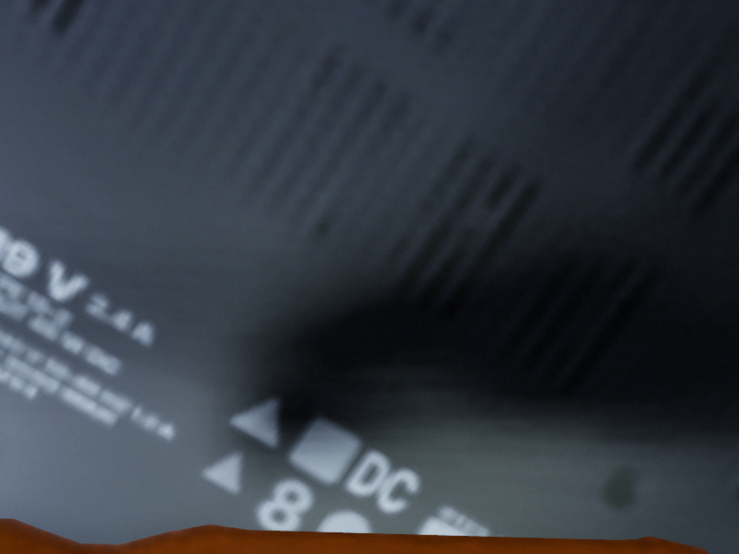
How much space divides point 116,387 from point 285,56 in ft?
0.17

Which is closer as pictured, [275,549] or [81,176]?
[275,549]

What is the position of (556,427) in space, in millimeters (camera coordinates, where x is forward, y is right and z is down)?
(124, 26, 21)

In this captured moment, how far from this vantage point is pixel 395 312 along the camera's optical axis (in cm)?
11.9

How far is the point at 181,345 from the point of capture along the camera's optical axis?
0.392ft

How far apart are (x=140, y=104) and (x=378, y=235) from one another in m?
0.04

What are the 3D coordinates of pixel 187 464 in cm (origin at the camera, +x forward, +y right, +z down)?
(12.4, -2.6, 2.7)

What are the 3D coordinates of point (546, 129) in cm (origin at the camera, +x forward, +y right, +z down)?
(11.4, 2.3, -1.9)

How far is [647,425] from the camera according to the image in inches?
4.91

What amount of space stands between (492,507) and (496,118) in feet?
0.18

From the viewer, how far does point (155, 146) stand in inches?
4.44

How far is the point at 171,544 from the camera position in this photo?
0.08m

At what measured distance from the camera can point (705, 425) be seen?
12.5 centimetres

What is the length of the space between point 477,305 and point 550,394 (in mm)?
17

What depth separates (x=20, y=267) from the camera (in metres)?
0.12

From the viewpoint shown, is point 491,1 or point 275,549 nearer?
point 275,549

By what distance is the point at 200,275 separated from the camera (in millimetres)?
117

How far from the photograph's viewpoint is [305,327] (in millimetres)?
119

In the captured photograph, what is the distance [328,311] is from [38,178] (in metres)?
0.04
